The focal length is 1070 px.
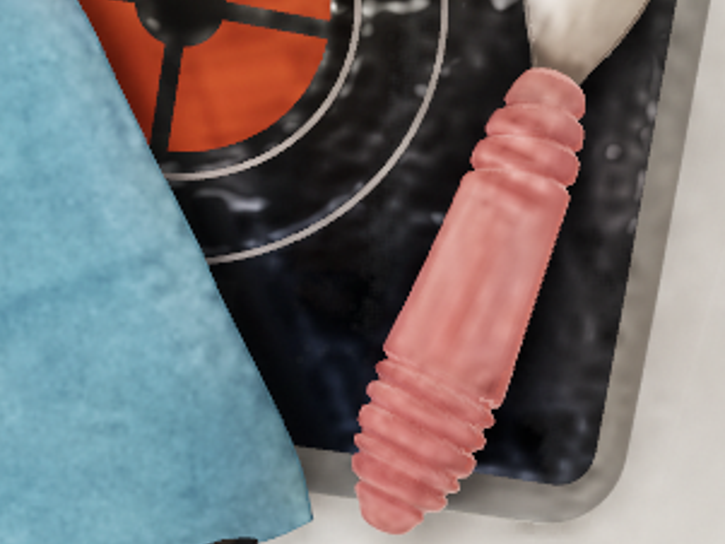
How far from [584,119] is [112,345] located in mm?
91

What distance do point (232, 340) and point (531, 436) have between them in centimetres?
5.7

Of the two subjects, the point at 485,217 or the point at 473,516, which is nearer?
the point at 485,217

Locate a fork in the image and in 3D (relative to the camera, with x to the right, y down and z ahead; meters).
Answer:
[454,302], at (0.015, 0.005, 0.172)

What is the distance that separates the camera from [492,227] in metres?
0.17

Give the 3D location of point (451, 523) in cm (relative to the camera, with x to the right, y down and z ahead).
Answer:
(1.7, 4.7, 19.7)

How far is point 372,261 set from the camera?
0.617ft

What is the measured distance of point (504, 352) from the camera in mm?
174

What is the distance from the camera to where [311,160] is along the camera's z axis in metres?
0.19

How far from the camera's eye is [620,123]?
189 mm

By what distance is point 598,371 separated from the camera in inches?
7.54

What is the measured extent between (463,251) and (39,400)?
0.07 metres

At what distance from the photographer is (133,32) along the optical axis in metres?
0.18

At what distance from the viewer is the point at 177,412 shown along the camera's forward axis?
18.1 centimetres

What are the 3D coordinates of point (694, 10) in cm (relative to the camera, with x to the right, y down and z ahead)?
(5.9, -4.6, 18.7)

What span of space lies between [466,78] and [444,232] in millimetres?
30
